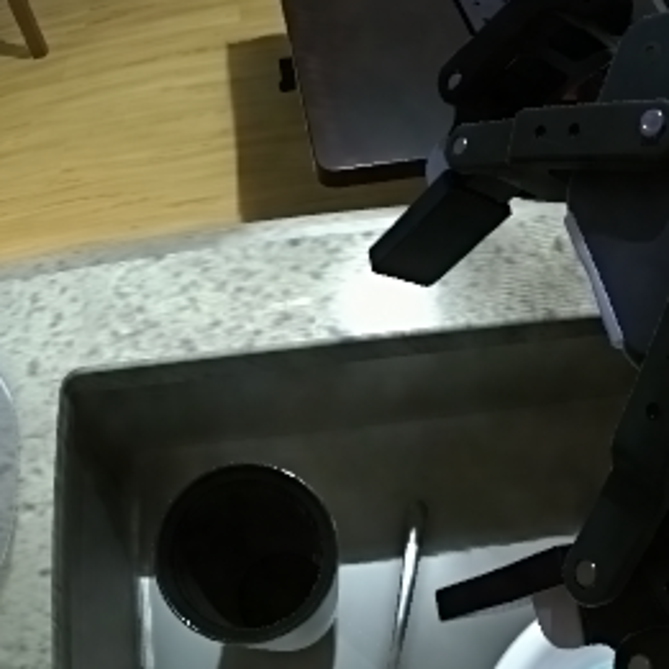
farther item, pixel (498, 529) vs pixel (93, 208) = pixel (93, 208)
the tumbler at (270, 560) z-depth (millimetres) = 429
nearer the camera, pixel (480, 196) or pixel (285, 265) = pixel (480, 196)
pixel (88, 347) vs pixel (278, 575) farther = pixel (278, 575)
straight-line distance pixel (498, 529) to the tumbler at (270, 560) (millimetres) = 164
pixel (3, 160) depth (from camera) (millimetres) = 1639
estimated 3D distance, pixel (93, 208) to pixel (3, 160) (millimetres) = 395
